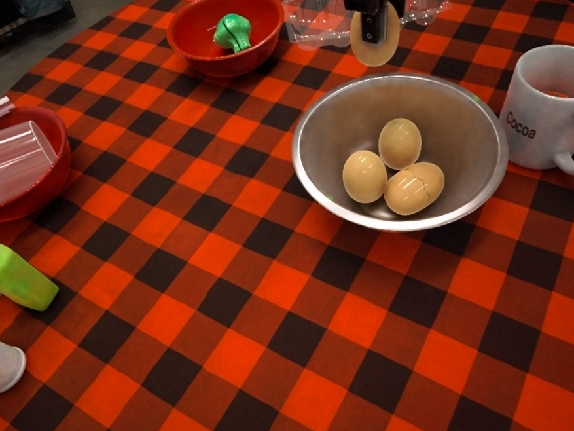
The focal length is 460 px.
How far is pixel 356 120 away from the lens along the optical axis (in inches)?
20.05

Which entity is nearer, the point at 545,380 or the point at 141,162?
the point at 545,380

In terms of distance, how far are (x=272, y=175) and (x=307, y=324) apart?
184mm

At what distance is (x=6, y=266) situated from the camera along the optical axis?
414mm

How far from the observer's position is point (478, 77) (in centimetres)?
57.4

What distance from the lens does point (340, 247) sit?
464 mm

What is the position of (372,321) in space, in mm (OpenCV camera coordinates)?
(78, 96, 417)

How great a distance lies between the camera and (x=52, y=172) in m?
0.513

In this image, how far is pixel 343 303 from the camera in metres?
0.430

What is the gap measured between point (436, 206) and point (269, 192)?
18.0 centimetres

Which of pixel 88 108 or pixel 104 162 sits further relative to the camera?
pixel 88 108

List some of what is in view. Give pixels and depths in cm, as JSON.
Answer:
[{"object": "green bottle", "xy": [31, 289], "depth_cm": 44.6}, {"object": "egg", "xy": [433, 176], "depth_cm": 44.5}, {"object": "white mug", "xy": [533, 128], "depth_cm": 44.4}]

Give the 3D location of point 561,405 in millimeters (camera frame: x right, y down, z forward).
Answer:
(214, 148, 358)

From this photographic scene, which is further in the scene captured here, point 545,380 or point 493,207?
point 493,207

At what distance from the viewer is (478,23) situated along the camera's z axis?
0.635m

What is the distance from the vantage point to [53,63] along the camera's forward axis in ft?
2.368

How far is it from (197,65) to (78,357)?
38.2 cm

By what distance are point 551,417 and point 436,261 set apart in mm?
154
